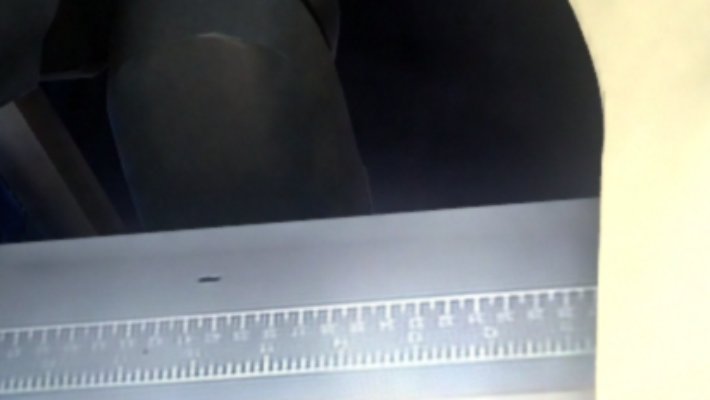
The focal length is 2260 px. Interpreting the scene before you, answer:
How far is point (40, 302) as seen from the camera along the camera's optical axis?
0.793 meters

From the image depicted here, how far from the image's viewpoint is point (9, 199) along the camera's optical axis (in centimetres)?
166.1

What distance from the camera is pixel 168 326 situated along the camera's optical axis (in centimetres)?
77.7

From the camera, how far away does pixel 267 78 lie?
3.008 feet

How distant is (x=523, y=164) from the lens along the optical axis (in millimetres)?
1669

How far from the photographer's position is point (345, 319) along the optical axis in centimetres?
76.3

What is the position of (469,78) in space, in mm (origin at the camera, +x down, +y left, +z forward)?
(-92, -87, 1718)

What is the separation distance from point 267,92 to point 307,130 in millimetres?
25

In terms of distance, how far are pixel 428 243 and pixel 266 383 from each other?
0.073m

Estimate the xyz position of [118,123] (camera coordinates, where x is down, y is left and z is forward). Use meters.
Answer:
(-0.031, 0.097, 0.942)

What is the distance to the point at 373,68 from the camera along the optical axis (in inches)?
68.60

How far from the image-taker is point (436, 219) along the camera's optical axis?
77.6cm

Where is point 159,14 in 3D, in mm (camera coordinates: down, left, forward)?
(-74, 78, 921)

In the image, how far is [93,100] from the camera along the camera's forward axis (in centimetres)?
178.3
